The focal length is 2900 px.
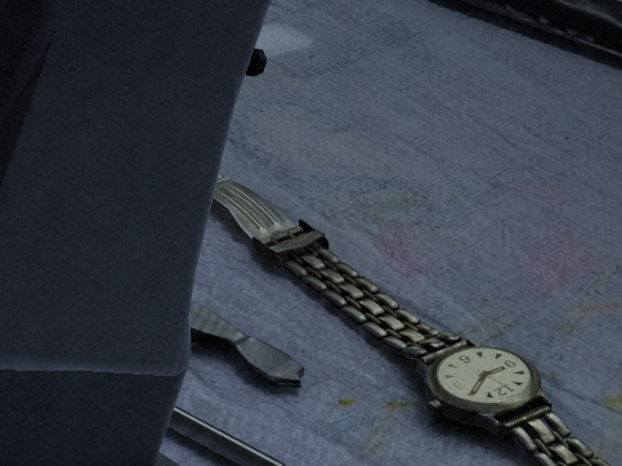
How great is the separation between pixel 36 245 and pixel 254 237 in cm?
34.9

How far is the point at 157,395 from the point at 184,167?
3.4 centimetres

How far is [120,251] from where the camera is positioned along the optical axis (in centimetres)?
41.1

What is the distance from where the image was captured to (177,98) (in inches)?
16.22

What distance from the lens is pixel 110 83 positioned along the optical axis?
401mm

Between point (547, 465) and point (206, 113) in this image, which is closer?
point (206, 113)

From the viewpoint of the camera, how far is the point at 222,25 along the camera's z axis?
41.3 cm

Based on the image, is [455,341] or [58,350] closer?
[58,350]

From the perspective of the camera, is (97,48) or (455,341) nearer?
(97,48)

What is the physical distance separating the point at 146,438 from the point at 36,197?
0.153ft

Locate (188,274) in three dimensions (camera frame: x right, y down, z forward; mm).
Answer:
(-18, 6, 425)

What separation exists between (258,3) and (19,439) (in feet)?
0.234

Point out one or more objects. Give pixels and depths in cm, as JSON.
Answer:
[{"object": "small gold tone wristwatch", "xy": [506, 377], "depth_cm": 68.8}, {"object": "black tool pouch", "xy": [528, 0], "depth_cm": 84.7}]

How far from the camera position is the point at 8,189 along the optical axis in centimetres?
39.4

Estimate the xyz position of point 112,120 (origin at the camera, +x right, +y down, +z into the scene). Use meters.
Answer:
(-0.028, -0.016, 0.404)

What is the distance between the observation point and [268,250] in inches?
29.24

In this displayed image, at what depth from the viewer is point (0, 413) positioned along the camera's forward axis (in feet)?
1.315

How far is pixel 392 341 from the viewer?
70.9 cm
